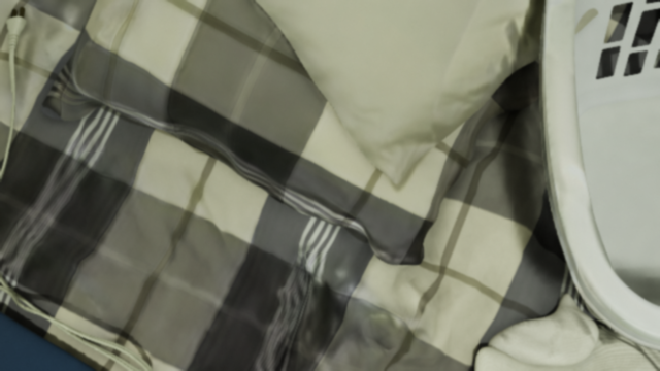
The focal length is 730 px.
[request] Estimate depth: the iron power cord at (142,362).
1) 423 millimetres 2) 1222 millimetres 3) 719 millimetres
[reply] 3
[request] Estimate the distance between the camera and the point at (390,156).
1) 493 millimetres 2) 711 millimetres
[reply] 2
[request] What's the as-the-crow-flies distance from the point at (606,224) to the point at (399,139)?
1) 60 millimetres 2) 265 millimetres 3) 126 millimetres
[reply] 2
